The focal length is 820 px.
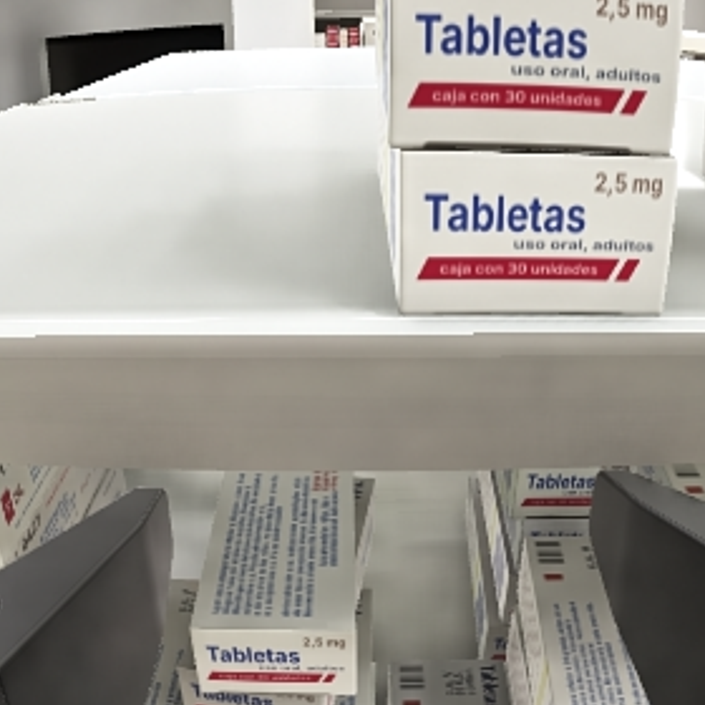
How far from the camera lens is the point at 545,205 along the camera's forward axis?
0.117m

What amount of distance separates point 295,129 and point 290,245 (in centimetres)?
13.8

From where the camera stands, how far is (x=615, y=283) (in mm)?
122

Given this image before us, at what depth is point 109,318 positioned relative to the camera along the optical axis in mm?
125

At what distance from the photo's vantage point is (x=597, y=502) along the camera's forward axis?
0.352 feet

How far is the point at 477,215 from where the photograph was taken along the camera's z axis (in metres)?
0.118

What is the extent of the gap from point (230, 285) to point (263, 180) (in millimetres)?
80

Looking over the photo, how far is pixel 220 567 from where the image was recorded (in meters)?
0.220

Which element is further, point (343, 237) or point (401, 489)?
point (401, 489)

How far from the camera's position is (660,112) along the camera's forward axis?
0.361 feet

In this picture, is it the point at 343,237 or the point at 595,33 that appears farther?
the point at 343,237

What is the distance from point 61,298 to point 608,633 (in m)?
0.184

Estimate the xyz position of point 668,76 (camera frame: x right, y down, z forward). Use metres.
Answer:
(0.046, -0.040, 0.108)

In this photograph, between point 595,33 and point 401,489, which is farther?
point 401,489

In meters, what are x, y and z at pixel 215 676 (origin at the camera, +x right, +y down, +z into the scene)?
(-0.036, 0.087, 0.206)

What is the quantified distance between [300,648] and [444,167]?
5.37 inches

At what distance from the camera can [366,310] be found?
0.127 metres

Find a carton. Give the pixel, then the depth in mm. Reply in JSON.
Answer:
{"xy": [502, 59], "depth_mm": 108}
